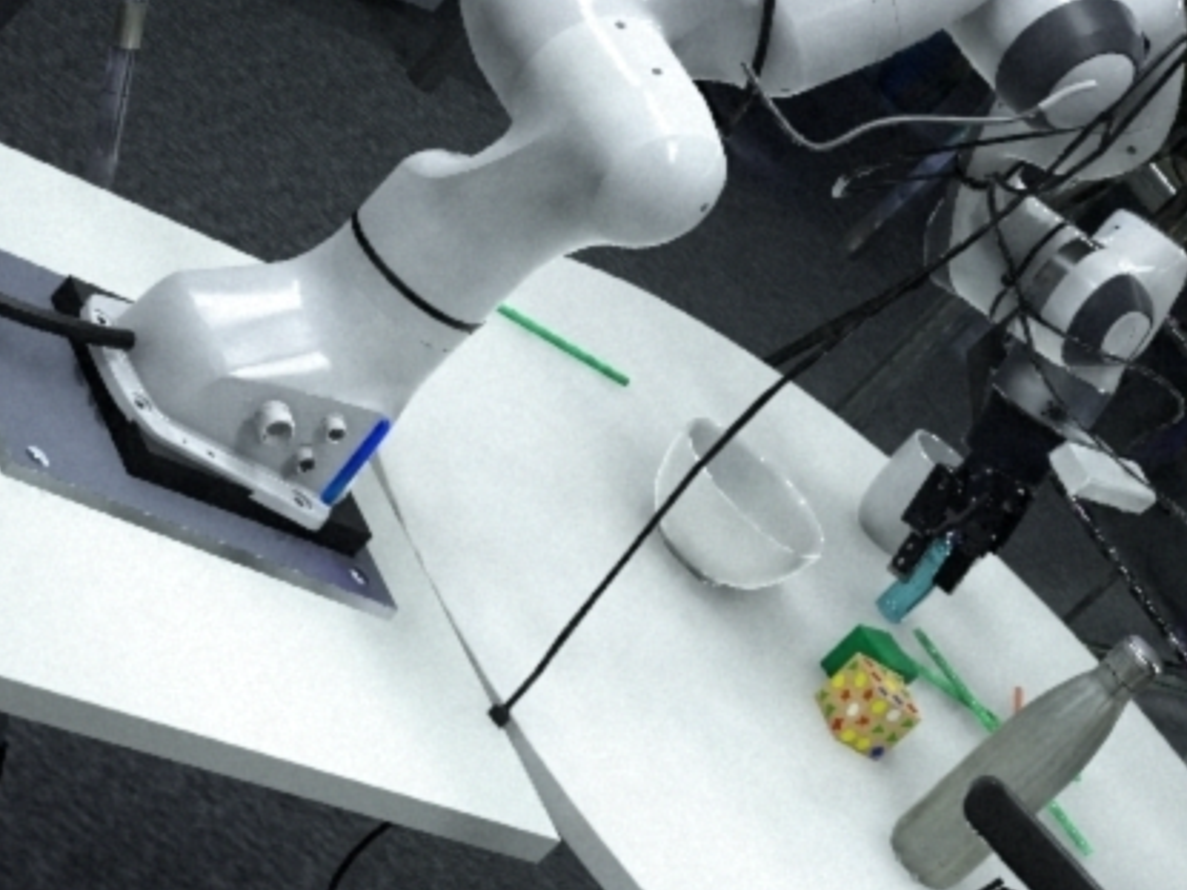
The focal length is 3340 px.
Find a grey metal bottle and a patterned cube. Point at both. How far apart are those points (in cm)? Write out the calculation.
Grey metal bottle: pixel (1036, 768), depth ≈ 254.5 cm
Patterned cube: pixel (859, 708), depth ≈ 267.8 cm
Difference in the image plane ≈ 13.5 cm
Depth difference = 267.8 - 254.5 = 13.3 cm
Straight-line distance = sqrt(difference in the image plane^2 + depth difference^2) = sqrt(13.5^2 + 13.3^2) = 19.0 cm
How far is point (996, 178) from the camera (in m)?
2.477
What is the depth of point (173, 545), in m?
2.112
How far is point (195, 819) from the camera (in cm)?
340.1
